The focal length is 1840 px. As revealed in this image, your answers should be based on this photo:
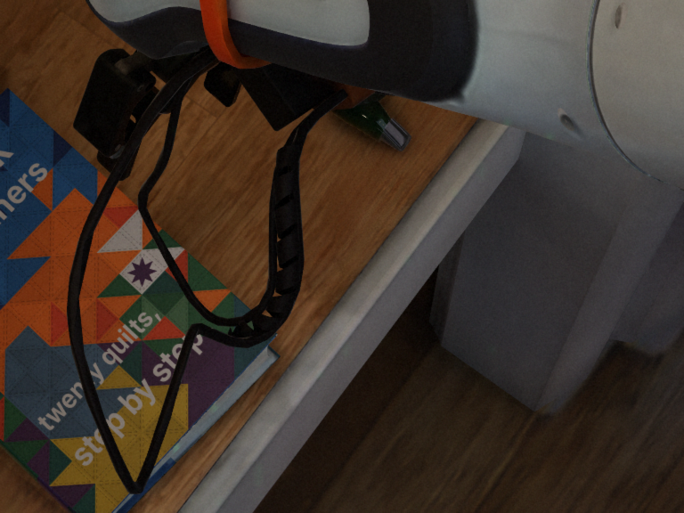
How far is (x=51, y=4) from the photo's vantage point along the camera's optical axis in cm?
123.5

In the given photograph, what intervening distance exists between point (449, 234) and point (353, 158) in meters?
0.117

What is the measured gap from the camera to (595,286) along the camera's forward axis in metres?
1.496

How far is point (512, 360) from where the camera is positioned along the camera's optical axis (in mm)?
1799

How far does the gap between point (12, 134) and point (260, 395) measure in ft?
0.739

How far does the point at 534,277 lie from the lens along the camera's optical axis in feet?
5.102

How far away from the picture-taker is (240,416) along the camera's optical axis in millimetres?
1148

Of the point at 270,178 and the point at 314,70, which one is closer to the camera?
the point at 314,70

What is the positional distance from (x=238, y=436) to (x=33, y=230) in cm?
18.0

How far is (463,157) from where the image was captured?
120.9 centimetres

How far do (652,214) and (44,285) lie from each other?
484 millimetres

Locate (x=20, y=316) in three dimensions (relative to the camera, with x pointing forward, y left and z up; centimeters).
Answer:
(112.3, 19.6, -3.7)

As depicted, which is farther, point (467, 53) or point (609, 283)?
point (609, 283)

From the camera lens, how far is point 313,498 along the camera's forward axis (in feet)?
6.141

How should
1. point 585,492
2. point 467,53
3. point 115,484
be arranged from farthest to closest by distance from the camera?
point 585,492
point 115,484
point 467,53

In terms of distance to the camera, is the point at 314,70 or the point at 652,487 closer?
the point at 314,70

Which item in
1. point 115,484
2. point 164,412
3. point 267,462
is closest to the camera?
point 164,412

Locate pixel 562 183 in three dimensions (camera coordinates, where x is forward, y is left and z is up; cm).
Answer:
(134.5, -16.1, 5.3)

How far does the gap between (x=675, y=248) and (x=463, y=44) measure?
1.037 m

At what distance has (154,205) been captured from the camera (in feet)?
3.907

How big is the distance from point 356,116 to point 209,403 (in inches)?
8.68

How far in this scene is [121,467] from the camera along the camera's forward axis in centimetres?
80.4

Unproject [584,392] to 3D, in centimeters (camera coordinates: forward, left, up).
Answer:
(190.8, -25.2, -14.1)
